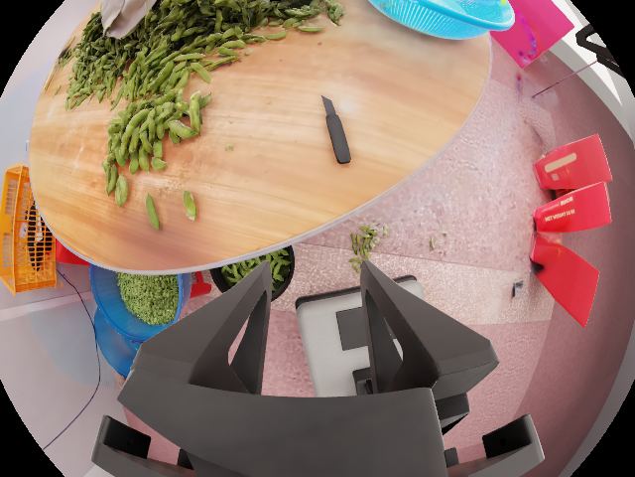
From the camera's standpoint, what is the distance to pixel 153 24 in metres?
0.187

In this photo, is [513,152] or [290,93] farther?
[513,152]

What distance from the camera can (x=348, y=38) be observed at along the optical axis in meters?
0.247

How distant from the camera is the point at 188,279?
70.3 cm

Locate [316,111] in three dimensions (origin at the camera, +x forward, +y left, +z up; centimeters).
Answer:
(24.5, 0.2, 14.3)

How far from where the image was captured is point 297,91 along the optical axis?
0.806ft

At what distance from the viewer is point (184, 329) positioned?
0.054 m

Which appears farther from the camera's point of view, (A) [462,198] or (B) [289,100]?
(A) [462,198]

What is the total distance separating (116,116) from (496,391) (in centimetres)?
196.4

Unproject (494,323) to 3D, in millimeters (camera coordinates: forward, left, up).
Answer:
(980, -949, -454)

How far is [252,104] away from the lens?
0.245m

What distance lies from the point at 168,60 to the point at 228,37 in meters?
0.090

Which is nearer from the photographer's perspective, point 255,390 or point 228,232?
point 255,390

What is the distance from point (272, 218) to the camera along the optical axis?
0.799 feet

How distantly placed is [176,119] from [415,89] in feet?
0.988

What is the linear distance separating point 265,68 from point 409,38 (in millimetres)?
217

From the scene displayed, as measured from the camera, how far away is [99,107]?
24.5 centimetres
